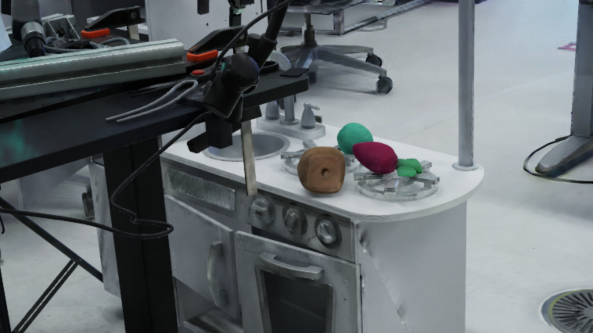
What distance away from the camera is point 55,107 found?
110.1cm

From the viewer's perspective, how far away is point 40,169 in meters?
0.944

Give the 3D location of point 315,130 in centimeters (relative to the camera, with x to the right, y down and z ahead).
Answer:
(3.6, -6.7, 175.3)

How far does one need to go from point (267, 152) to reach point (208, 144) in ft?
2.319

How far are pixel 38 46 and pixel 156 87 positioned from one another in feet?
0.575

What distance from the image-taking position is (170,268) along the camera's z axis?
4.661 ft

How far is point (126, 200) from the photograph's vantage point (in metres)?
1.369

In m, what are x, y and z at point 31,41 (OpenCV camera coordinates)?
(-0.346, -0.163, 1.213)

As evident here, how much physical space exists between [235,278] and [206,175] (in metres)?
0.193

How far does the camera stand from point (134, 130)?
1015 millimetres

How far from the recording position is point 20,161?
36.53 inches

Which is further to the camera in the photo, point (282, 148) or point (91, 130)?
point (282, 148)

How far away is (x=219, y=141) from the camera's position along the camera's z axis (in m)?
1.069

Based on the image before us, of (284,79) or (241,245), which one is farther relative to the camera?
(241,245)

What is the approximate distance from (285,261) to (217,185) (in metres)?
0.201

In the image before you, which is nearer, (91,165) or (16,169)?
(16,169)

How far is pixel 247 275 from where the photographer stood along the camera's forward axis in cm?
160.9
